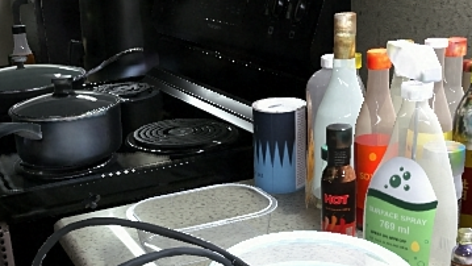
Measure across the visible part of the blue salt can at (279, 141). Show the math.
Actual size: about 15.8 cm
Opposite edges: (279, 97), (279, 193)
Size in the image = 193 - 97 = 96 px
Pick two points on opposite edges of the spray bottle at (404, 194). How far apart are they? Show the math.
Actual size: about 10.0 cm
Opposite edges: (365, 194), (456, 194)
Size in the image = 456 - 365 = 91 px
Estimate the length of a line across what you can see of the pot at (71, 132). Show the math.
Actual size: about 7.8 cm
Opposite edges: (39, 121), (45, 167)
Size in the image = sqrt((45 - 39)^2 + (167 - 121)^2) = 46 px
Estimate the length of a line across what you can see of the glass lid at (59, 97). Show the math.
Actual size: about 16.0 cm
Opposite edges: (21, 102), (110, 92)
Size in the image = sqrt((110 - 21)^2 + (102 - 92)^2) = 90 px
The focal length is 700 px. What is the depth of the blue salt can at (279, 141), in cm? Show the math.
Distance = focal length * actual size / size in the image = 700 * 15.8 / 96 = 115.2 cm
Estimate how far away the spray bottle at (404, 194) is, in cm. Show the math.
Distance = focal length * actual size / size in the image = 700 * 10.0 / 91 = 76.9 cm
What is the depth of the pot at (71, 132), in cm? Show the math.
Distance = focal length * actual size / size in the image = 700 * 7.8 / 46 = 118.7 cm
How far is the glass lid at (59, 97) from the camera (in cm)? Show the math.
Distance = focal length * actual size / size in the image = 700 * 16.0 / 90 = 124.4 cm
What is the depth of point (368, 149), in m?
0.93
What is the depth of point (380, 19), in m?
1.21
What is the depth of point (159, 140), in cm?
129.2
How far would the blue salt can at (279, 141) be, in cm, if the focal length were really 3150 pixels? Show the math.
Distance = focal length * actual size / size in the image = 3150 * 15.8 / 96 = 518.4 cm
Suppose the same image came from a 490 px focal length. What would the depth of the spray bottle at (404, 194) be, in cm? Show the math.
Distance = focal length * actual size / size in the image = 490 * 10.0 / 91 = 53.8 cm
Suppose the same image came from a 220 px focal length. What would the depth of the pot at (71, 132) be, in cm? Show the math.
Distance = focal length * actual size / size in the image = 220 * 7.8 / 46 = 37.3 cm
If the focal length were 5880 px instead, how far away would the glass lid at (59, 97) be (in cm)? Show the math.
Distance = focal length * actual size / size in the image = 5880 * 16.0 / 90 = 1045.3 cm
